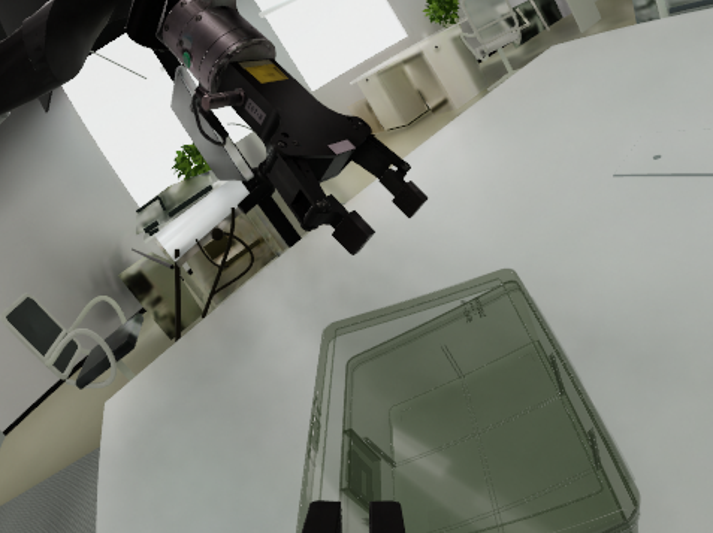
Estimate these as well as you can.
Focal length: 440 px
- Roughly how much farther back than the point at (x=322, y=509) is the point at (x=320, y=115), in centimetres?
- The point at (x=320, y=115) sits 18.3 cm further back.
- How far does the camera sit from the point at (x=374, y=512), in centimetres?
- I'd say 9.0 cm.
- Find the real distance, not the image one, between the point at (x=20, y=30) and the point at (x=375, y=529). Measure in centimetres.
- Close to 38.1 cm.
